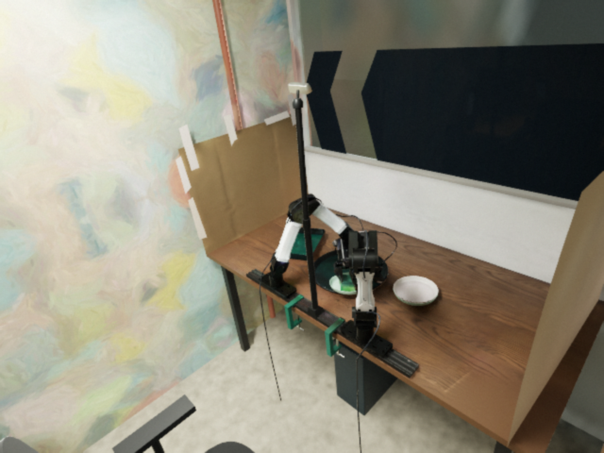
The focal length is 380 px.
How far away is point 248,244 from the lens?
6.955 feet

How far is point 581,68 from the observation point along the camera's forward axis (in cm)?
126.4

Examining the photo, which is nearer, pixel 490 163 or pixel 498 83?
pixel 498 83

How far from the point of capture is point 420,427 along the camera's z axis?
1864mm

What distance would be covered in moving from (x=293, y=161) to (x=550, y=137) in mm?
1358

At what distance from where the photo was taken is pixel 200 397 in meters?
2.14

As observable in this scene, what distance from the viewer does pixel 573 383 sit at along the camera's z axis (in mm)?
1181

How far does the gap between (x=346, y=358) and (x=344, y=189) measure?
96.4 centimetres

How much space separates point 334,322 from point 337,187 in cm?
100.9

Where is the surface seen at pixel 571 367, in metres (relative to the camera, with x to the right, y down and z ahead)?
(0.885, 0.463, 1.232)

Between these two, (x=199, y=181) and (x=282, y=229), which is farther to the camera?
(x=282, y=229)

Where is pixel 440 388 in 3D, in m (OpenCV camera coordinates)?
(0.447, 0.523, 1.212)

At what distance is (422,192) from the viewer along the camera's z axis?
187.0 cm

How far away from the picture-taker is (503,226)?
1.64 metres

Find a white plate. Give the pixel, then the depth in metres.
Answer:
(406, 290), 1.633 metres

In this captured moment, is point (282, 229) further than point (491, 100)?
Yes

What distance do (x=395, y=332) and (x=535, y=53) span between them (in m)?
1.13

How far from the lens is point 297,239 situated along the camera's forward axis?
82.70 inches
